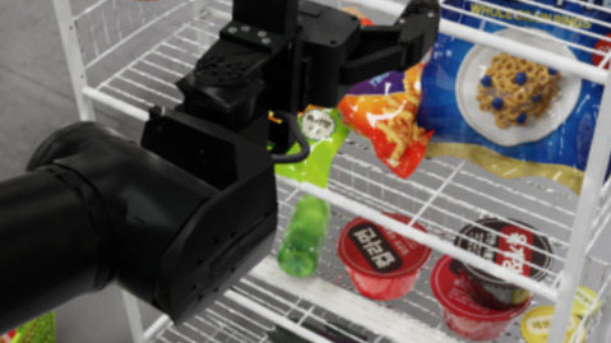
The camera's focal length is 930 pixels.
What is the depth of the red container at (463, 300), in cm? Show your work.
Actual size ≈ 11.7 cm
Edges: (431, 285), (513, 323)
Apparent size = √((513 - 431)² + (323 - 285)²) = 90 px
Distance from the camera = focal length · actual size / apparent size = 930 · 11.7 / 90 = 120.9 cm
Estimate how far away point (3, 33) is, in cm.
251.8
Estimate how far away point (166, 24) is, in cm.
251.6
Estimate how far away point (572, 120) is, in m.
1.000
